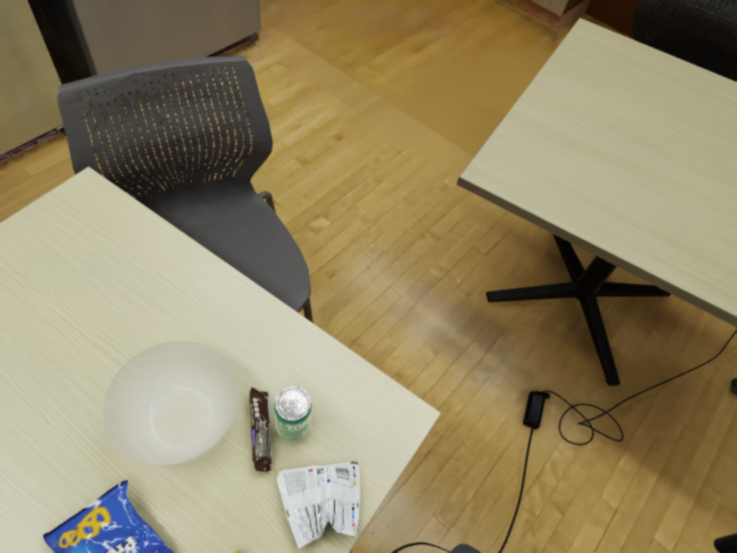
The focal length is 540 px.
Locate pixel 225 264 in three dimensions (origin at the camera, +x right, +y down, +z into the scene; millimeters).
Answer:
(-286, -24, 1085)

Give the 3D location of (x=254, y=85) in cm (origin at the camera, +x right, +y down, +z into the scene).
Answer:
(-26.7, -44.7, 127.7)

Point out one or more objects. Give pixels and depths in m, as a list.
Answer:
- white snack bag [304, 504]: 0.823 m
- translucent white bowl [195, 403]: 0.917 m
- brown snack bar [264, 450]: 0.865 m
- green soda can [292, 411]: 0.825 m

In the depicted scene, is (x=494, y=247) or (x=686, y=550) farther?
(x=494, y=247)

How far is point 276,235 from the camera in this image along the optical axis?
149.3 cm

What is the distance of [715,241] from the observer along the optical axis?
1275 mm

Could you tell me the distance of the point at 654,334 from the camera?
1984 millimetres

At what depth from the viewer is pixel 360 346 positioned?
181.3 centimetres

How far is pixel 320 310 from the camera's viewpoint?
187.1cm

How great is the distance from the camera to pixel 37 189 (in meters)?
2.017

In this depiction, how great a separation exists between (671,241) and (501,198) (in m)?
0.402

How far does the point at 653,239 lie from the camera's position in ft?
4.125

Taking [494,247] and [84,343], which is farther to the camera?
[494,247]

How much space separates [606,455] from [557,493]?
222mm

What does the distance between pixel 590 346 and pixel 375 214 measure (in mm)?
928

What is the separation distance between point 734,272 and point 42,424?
1416mm

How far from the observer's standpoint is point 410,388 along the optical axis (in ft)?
5.741

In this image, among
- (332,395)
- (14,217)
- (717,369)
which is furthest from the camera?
(717,369)
